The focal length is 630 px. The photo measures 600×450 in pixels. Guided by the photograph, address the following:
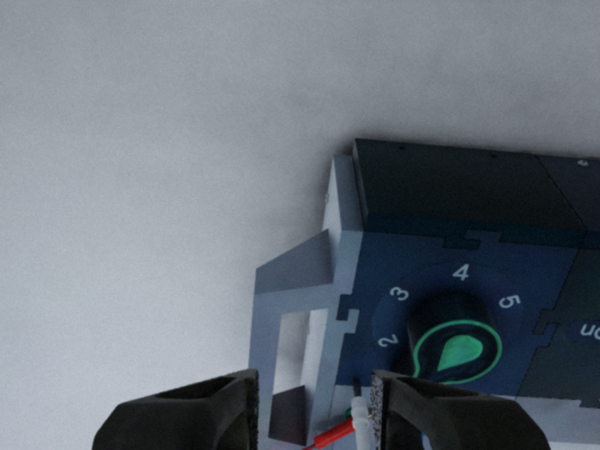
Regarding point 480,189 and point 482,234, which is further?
point 480,189

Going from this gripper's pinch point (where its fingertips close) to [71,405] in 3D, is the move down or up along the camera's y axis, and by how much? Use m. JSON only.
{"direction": "down", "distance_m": 0.084}

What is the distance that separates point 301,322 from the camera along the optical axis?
41.8 centimetres

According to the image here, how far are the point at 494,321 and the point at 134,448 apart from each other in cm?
23.3

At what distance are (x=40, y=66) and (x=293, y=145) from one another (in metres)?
0.137

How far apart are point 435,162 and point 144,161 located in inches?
6.27

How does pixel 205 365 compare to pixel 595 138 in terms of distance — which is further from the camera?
pixel 205 365

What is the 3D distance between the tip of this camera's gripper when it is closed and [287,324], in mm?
226

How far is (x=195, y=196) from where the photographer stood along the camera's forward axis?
364 mm

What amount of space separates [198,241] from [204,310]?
0.055 metres

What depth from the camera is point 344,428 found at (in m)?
0.342

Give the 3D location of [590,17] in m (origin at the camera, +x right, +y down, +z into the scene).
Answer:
(0.143, -0.102, 0.308)

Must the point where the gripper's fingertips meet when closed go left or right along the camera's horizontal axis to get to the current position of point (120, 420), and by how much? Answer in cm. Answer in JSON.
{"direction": "left", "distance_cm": 4.0}

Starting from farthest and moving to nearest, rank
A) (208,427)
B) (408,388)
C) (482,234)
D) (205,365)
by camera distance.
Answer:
1. (205,365)
2. (482,234)
3. (408,388)
4. (208,427)

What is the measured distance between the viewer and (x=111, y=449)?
11.6 centimetres

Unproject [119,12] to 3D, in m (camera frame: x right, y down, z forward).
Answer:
(-0.088, -0.104, 0.306)

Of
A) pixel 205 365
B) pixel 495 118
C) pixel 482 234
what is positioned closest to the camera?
pixel 482 234

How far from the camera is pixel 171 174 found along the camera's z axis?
356 millimetres

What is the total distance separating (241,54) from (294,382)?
0.241 m

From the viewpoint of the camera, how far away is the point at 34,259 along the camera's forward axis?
388 mm

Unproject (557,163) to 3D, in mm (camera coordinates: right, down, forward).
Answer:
(139, -33, 337)

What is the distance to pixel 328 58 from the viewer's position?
1.046ft

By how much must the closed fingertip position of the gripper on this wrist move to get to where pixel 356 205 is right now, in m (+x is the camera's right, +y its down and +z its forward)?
(0.022, -0.058, 0.105)

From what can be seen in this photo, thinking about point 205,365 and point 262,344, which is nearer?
point 262,344

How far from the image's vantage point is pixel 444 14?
307 mm

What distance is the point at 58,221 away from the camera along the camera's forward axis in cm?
37.3

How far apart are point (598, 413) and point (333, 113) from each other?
0.732 ft
